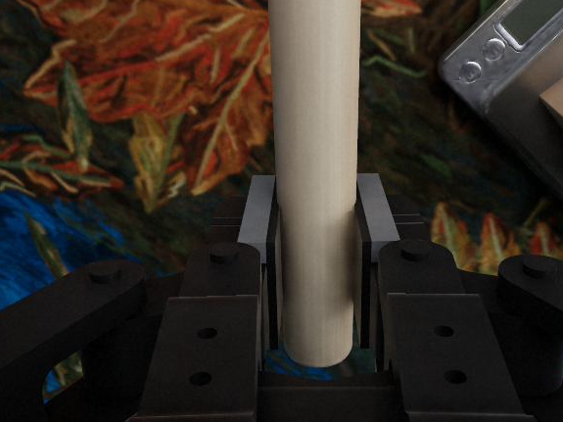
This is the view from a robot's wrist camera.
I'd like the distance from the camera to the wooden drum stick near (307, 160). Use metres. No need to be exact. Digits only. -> 0.13
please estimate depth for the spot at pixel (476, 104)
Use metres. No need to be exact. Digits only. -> 0.31
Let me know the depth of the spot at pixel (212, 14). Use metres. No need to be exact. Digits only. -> 0.31
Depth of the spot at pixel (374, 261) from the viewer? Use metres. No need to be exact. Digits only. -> 0.12
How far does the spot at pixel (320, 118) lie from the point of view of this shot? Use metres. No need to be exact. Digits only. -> 0.12
